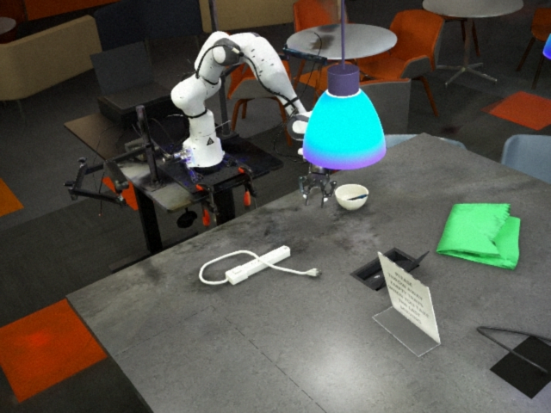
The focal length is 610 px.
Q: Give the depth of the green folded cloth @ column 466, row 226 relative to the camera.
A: 2.22 m
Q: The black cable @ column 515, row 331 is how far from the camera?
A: 1.80 m
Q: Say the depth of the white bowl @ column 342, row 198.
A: 2.47 m
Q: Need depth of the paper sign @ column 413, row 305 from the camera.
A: 1.77 m
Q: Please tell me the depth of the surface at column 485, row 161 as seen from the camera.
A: 2.68 m
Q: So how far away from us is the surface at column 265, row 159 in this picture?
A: 2.79 m
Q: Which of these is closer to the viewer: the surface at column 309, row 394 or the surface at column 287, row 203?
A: the surface at column 309, row 394
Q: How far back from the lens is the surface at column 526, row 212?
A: 2.33 m
